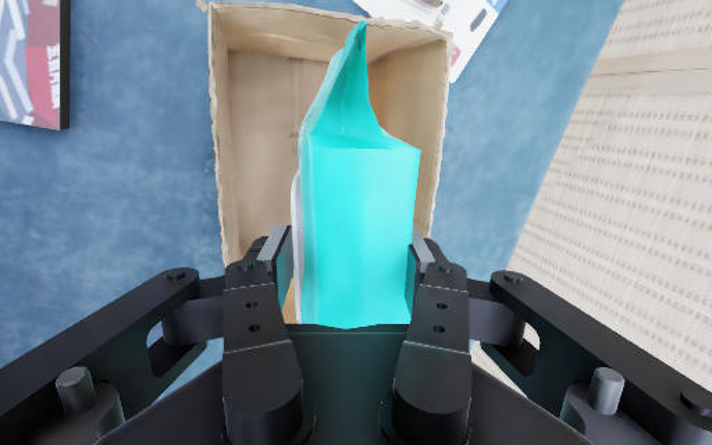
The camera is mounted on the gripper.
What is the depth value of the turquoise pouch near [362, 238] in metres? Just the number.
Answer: 0.132
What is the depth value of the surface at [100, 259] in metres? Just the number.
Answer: 0.336
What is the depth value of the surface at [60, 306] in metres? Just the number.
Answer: 0.339
